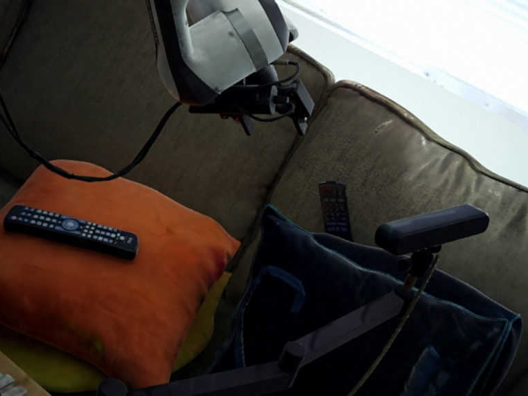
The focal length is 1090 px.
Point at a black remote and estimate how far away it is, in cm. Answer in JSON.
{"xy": [113, 239], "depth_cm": 173.9}
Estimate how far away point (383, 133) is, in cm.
200.4
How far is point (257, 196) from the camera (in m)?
2.075
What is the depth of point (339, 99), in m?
2.035
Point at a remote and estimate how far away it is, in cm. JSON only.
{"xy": [331, 199], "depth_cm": 192.0}
